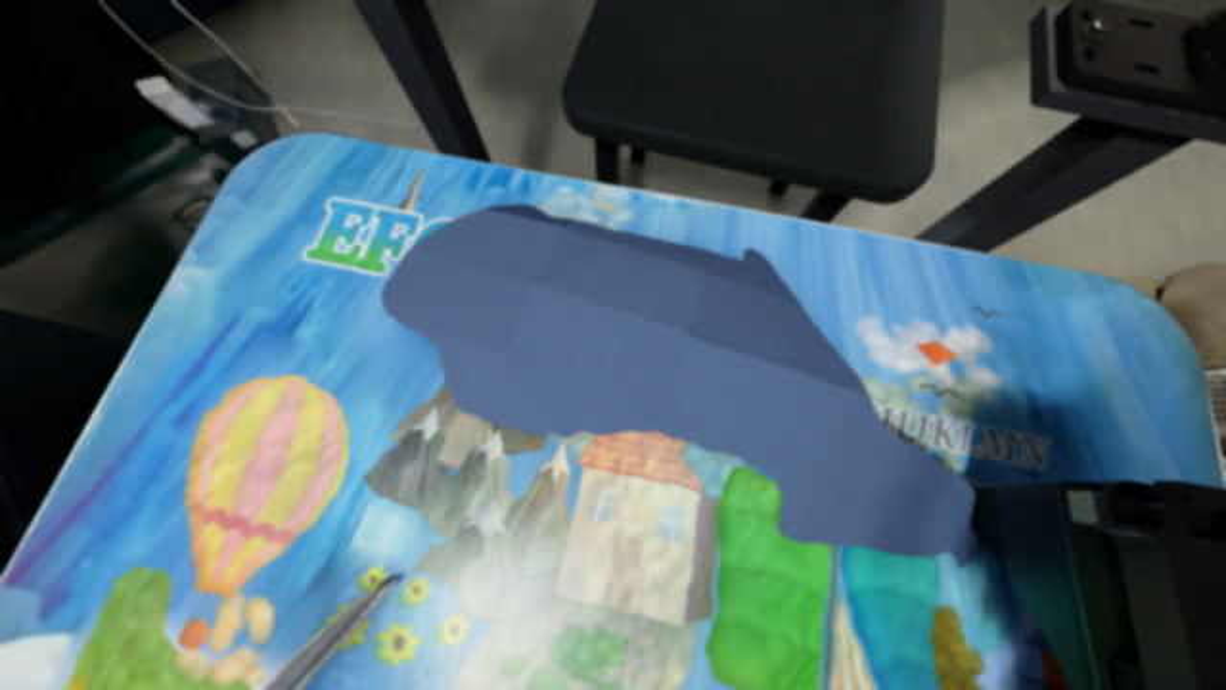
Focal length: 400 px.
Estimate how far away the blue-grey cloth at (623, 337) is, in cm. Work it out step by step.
Real size ≈ 28.7 cm
Edge pixels: (406, 253), (928, 455)
Apparent size = √((928 − 406)² + (455 − 253)²) = 560 px
Distance = focal length × real size / apparent size = 400 × 28.7 / 560 = 20.5 cm
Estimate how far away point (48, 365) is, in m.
0.403
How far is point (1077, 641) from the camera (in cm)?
13.0
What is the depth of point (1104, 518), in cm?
11.3
